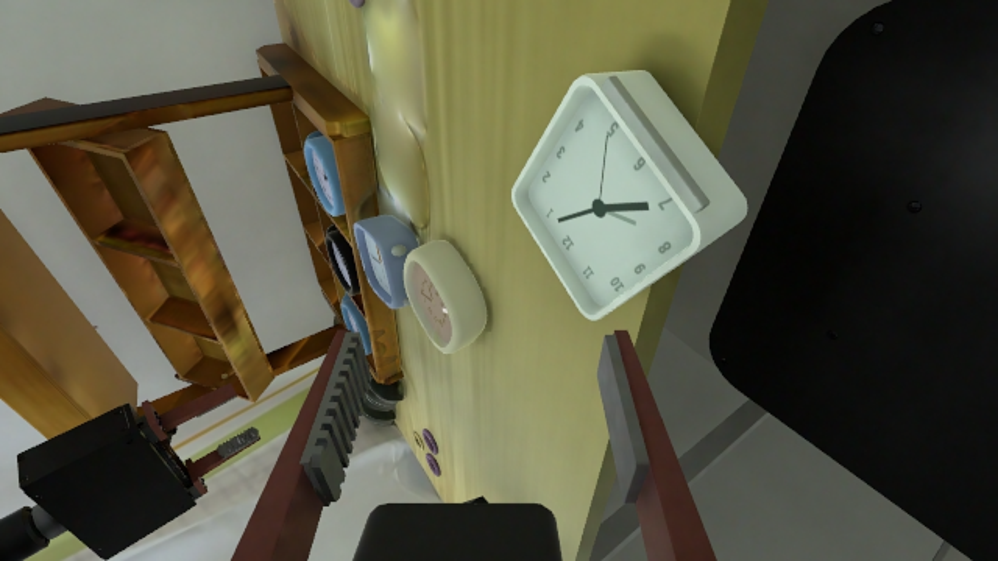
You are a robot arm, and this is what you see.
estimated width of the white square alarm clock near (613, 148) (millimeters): 90
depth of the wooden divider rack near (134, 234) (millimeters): 534
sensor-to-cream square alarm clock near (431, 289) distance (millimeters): 391
